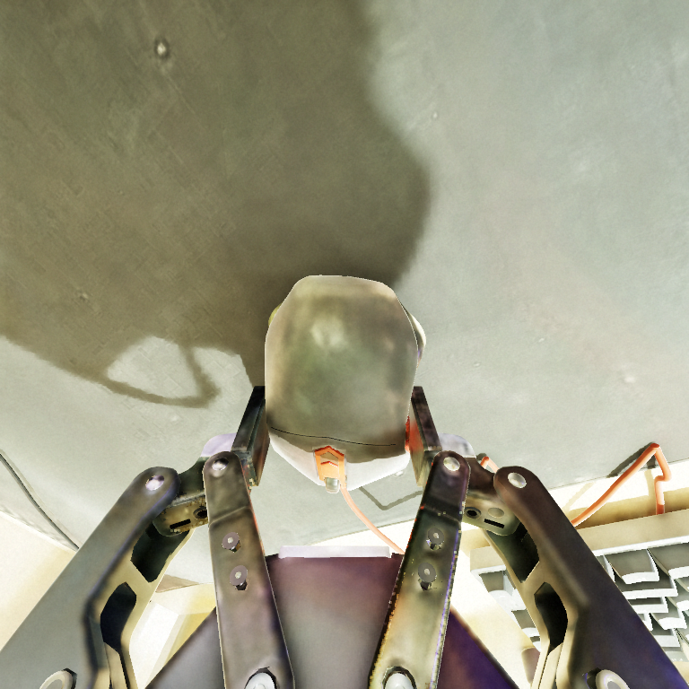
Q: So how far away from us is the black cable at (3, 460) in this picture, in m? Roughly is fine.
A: Approx. 0.25 m
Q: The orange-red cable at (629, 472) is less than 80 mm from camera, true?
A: No
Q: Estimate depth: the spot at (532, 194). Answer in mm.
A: Approx. 117 mm
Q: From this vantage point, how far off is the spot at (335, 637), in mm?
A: Approx. 67 mm
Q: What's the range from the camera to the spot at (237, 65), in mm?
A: Approx. 110 mm
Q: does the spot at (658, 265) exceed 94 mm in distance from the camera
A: Yes
